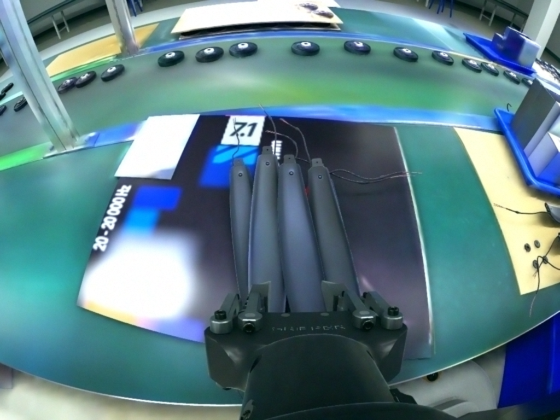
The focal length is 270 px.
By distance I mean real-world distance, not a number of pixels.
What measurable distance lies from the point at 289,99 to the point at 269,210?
284mm

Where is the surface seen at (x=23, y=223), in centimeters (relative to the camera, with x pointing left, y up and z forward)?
(47.2, -2.5, 34.8)

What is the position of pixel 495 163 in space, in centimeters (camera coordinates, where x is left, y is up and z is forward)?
(-42.2, 9.0, 41.5)

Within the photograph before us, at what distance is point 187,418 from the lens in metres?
0.77

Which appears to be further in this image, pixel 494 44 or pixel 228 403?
pixel 494 44

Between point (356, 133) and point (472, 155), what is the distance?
0.24 meters

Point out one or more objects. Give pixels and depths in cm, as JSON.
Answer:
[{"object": "white card", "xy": [149, 144], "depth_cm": 43.0}, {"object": "black round disc", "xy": [233, 50], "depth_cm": 61.9}, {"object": "dark grey headband", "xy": [300, 299], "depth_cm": 25.2}, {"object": "blue tray", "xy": [516, 149], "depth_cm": 39.6}]

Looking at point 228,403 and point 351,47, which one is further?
point 351,47

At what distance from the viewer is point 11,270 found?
0.972 ft

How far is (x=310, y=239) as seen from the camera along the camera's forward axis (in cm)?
29.4

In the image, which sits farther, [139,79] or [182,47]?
[182,47]

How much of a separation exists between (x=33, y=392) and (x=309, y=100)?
1.66m

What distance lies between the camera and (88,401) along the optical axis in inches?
29.47

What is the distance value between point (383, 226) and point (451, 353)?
0.612 ft

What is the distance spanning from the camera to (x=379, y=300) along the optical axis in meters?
0.13

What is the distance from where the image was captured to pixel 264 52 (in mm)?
629

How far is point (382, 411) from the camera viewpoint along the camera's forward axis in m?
0.03

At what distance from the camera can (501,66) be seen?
2.357 feet
